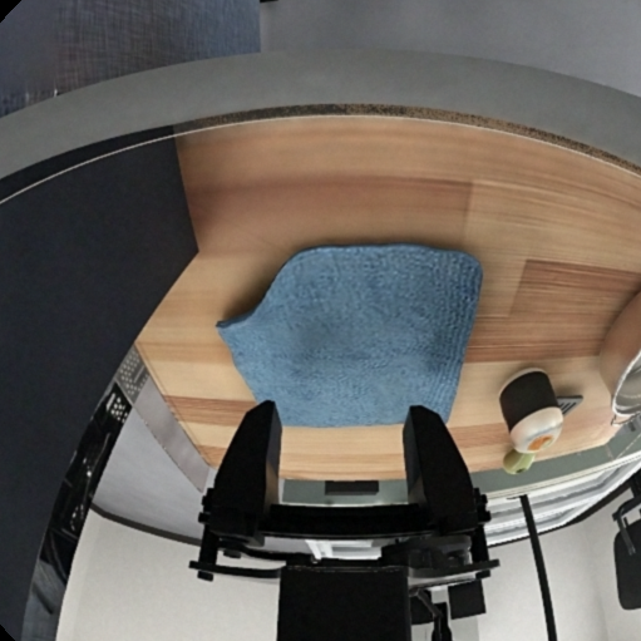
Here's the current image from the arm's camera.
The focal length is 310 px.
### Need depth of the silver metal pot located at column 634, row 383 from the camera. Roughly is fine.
Roughly 0.14 m

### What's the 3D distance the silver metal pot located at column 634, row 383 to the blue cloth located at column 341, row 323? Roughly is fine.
Roughly 0.21 m

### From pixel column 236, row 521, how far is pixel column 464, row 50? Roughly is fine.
Roughly 0.69 m

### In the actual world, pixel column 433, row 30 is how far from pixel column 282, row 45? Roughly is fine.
Roughly 0.27 m

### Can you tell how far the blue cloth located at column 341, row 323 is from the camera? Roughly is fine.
Roughly 0.13 m

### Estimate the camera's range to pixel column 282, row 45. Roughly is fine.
Roughly 0.41 m

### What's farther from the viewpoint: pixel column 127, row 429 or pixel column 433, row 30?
Pixel column 127, row 429

